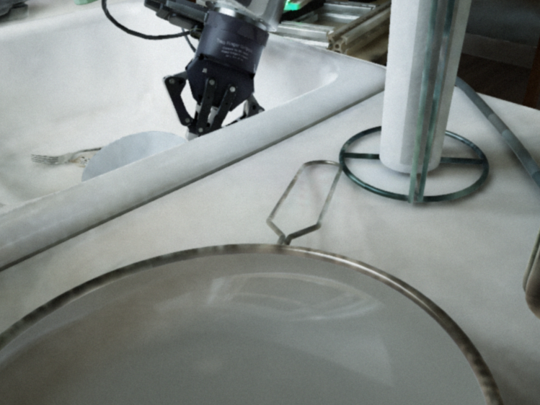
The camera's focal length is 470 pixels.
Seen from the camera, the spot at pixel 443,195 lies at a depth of 35.0 centimeters.
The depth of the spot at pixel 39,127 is 85.0 centimeters.
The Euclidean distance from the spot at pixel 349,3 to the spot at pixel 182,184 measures 81.8 centimeters.
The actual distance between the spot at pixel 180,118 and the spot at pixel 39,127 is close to 44.7 centimeters.
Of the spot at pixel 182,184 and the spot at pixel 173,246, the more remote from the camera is the spot at pixel 182,184.
